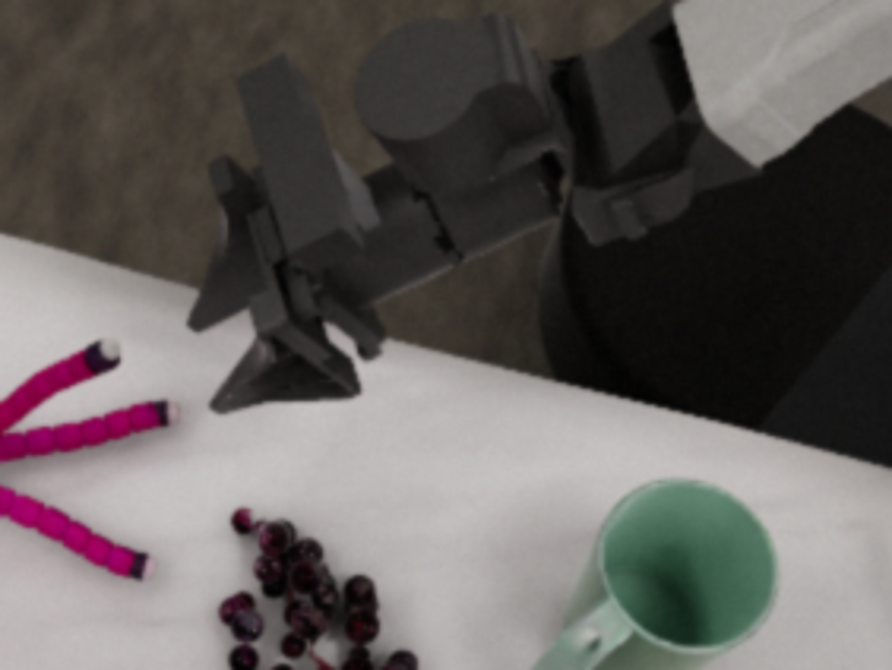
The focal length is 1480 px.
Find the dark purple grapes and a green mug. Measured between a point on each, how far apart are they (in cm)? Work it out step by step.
Dark purple grapes: pixel (359, 586), depth: about 75.6 cm
Green mug: pixel (694, 605), depth: about 79.2 cm
Offset in the image plane: about 18.1 cm
Depth offset = 79.2 - 75.6 = 3.6 cm
Straight-line distance = sqrt(offset in the image plane^2 + depth offset^2) = sqrt(18.1^2 + 3.6^2) = 18.5 cm
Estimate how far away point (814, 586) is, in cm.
81.7
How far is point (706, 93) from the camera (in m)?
0.61
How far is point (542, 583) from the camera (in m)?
0.81
